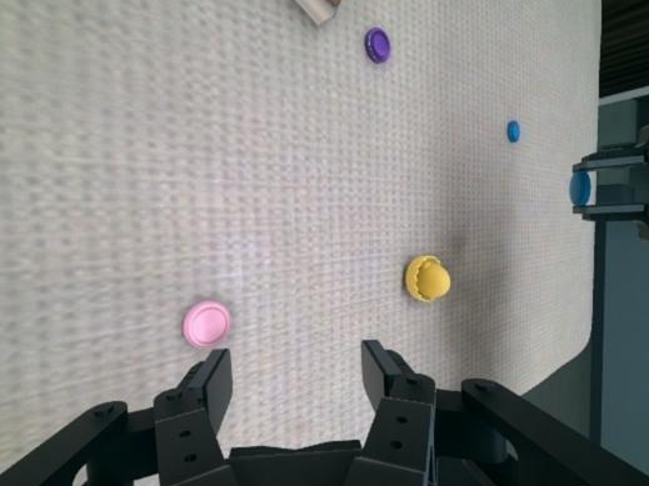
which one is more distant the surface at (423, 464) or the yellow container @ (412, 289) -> The yellow container @ (412, 289).
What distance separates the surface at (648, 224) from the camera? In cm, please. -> Roughly 27.1 cm.
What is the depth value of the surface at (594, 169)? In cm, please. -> Roughly 27.5 cm.
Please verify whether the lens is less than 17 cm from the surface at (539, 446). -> Yes.
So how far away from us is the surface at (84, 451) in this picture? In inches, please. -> Roughly 3.0 in.
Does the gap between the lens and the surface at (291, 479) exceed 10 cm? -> No.
